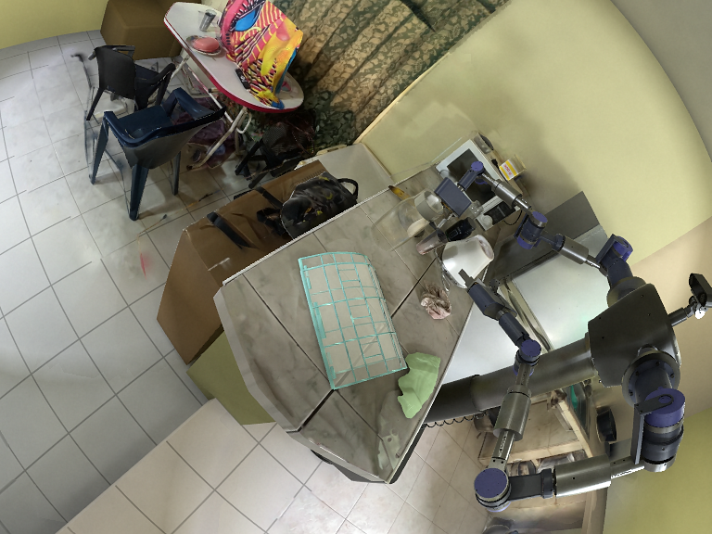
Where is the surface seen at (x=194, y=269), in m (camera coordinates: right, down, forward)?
(-0.546, 0.008, 0.997)

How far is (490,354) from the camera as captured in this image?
1.639 meters

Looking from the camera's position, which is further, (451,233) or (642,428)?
(451,233)

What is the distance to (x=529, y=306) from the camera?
1.409 m

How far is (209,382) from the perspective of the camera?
4.493ft

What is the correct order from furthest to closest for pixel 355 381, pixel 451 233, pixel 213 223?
pixel 451 233, pixel 213 223, pixel 355 381

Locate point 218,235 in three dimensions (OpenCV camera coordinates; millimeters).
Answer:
(-464, -108, 1017)

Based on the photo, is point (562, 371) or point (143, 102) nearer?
point (562, 371)

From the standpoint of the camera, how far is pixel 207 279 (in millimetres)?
967

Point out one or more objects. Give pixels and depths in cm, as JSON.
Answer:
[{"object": "turquoise grid panel", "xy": [354, 287], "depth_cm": 81.3}, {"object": "dark blue chair", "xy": [145, 146], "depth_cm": 126.8}, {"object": "crumpled rag", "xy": [442, 307], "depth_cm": 105.4}, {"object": "black backpack", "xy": [323, 206], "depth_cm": 118.0}, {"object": "green cloth", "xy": [428, 370], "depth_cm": 89.0}]

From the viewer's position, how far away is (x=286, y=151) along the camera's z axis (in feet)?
6.846

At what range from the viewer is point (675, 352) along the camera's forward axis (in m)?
0.543

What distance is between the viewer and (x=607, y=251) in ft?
3.384

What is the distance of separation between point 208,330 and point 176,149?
1.074 m

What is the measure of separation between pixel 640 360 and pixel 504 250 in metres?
1.250

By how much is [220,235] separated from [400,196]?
70.1 cm

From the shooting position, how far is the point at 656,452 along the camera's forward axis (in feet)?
1.173

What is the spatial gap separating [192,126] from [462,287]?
141.6 centimetres
